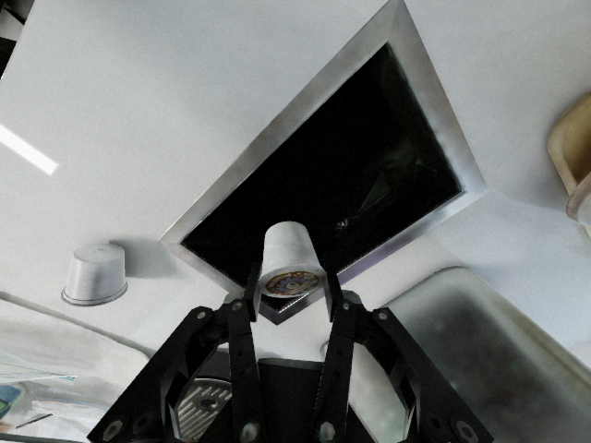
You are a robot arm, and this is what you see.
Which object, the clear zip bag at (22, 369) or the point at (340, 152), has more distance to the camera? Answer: The point at (340, 152) is farther.
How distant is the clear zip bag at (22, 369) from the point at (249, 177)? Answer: My estimate is 43.6 centimeters.
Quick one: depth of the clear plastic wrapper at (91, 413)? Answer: Maybe 37.0 centimeters.
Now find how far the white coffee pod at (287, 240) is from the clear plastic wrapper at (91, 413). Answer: I get 53.9 centimeters.
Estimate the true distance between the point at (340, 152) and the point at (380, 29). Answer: The distance is about 33.2 centimeters.
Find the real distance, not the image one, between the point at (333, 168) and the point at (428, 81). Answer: My estimate is 33.0 centimeters.
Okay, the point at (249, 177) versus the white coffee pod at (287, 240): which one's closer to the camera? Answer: The white coffee pod at (287, 240) is nearer the lens.
